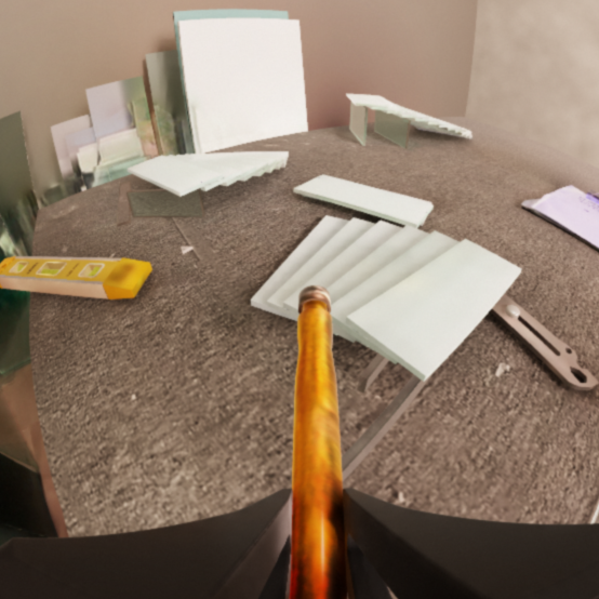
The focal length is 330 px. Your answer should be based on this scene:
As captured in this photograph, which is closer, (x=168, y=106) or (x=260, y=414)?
(x=260, y=414)

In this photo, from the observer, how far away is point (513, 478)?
0.462 ft

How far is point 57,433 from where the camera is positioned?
0.530 ft

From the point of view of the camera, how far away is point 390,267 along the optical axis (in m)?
0.243

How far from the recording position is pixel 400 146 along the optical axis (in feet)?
1.979

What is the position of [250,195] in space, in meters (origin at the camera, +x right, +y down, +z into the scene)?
(-0.064, -0.133, 0.409)

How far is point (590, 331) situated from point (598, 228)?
262mm

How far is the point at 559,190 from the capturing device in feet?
1.436

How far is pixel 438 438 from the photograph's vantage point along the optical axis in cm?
16.7

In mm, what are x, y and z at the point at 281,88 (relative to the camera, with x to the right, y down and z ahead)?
(-86, -938, 1272)

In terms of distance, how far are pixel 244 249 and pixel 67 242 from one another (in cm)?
23.2

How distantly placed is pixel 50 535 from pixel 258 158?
1.080 m

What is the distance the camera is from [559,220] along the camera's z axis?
0.357 m

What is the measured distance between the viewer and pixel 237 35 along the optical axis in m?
1.033

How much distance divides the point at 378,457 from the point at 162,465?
11.6cm

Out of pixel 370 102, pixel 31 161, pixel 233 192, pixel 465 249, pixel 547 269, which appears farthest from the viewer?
pixel 31 161

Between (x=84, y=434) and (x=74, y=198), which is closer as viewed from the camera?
(x=84, y=434)
